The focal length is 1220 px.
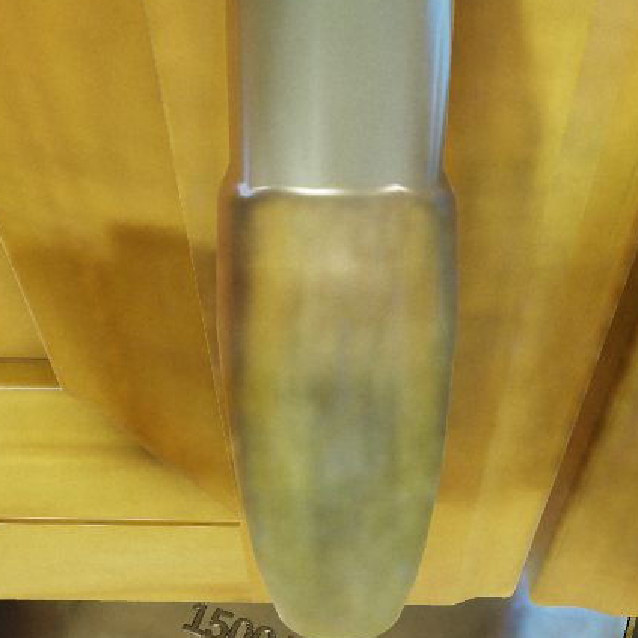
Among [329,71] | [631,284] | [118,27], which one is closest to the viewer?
[329,71]

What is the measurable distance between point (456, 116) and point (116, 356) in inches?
2.09

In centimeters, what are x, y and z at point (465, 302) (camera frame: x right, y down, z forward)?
(1.2, -0.1, 10.2)

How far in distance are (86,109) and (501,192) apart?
3.1 cm

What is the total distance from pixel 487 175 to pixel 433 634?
46.4cm

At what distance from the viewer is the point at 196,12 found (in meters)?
0.075

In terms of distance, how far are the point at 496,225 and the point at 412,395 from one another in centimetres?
2.8

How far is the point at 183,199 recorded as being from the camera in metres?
0.091

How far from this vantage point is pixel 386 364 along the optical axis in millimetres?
65

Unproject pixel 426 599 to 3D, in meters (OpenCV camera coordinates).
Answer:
(0.015, 0.039, 0.168)

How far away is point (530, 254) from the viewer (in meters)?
0.096

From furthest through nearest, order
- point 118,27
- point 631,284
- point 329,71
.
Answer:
point 631,284
point 118,27
point 329,71

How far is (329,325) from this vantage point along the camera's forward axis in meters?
0.062

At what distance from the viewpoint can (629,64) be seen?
0.081m

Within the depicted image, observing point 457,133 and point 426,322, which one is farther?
point 457,133

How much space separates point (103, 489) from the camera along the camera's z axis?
0.145 metres

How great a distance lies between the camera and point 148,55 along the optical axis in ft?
0.263

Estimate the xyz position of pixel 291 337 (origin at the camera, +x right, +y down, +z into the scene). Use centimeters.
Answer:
(-0.1, 0.1, 6.3)

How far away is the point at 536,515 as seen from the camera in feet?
0.501

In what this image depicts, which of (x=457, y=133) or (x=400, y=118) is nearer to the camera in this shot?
(x=400, y=118)

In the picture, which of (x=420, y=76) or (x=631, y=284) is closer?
(x=420, y=76)
